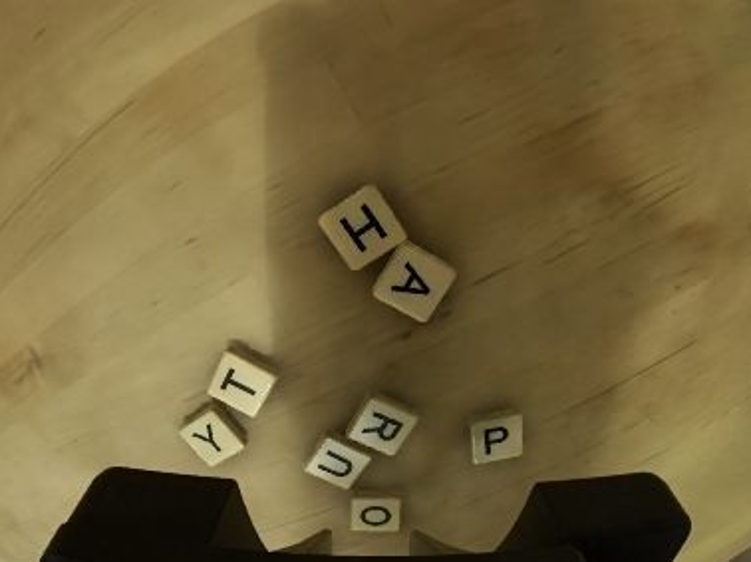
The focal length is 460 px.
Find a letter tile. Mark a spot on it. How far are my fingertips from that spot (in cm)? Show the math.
Where the fingertips would meet: at (371, 539), depth ≈ 15.2 cm
Letter tile: at (412, 281), depth ≈ 13.2 cm
Ahead = object depth - fingertip depth = 13.2 - 15.2 = -2.0 cm
Right of the fingertips ≈ 1.3 cm
Down from the fingertips ≈ -8.9 cm
Straight-line distance = sqrt(ahead^2 + right^2 + down^2) = sqrt((-2.0)^2 + 1.3^2 + (-8.9)^2) = 9.2 cm
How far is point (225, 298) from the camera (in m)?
0.138
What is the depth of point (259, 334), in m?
0.143
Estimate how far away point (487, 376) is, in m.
0.150
